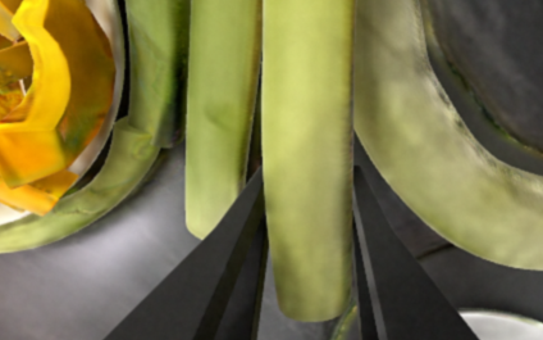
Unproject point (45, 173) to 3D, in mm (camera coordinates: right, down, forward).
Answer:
(-93, -2, 158)

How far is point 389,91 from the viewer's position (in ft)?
0.409

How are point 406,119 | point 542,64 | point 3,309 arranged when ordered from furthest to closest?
point 3,309 > point 542,64 > point 406,119

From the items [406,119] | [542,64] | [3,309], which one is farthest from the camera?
[3,309]

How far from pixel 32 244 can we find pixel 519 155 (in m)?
0.289

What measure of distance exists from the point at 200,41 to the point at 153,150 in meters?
0.067

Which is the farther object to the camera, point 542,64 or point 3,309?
point 3,309

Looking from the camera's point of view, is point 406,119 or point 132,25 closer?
point 406,119

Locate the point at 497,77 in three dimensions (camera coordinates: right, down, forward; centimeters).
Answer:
(13.3, -5.4, 15.6)

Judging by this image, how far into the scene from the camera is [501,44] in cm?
14.9

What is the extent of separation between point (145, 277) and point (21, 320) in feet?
0.301

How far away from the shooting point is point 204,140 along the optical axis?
171 millimetres

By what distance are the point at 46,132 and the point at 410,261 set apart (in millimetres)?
141

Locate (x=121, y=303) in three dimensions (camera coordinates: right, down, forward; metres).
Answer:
(-0.094, 0.083, 0.252)

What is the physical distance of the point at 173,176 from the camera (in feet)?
0.695

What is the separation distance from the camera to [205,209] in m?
0.185

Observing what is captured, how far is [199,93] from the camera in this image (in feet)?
0.537

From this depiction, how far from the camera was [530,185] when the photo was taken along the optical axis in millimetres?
138

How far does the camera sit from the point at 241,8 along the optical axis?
0.480ft

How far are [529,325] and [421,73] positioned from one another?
0.176 m

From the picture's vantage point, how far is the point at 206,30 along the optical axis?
6.01 inches

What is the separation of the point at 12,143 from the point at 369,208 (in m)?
0.141
